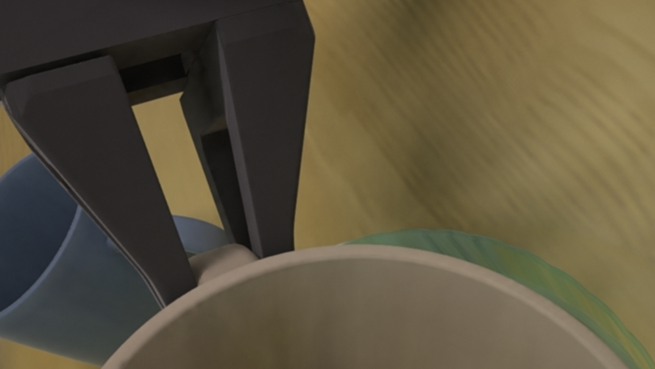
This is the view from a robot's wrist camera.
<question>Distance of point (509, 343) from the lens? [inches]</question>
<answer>about 4.9in</answer>
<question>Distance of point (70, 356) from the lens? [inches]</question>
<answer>about 12.9in</answer>
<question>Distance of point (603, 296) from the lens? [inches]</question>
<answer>about 10.3in</answer>
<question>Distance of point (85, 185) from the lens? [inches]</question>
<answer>about 5.3in</answer>
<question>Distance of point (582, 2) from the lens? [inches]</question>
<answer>about 13.2in</answer>
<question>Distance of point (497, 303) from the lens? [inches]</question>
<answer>about 4.8in</answer>
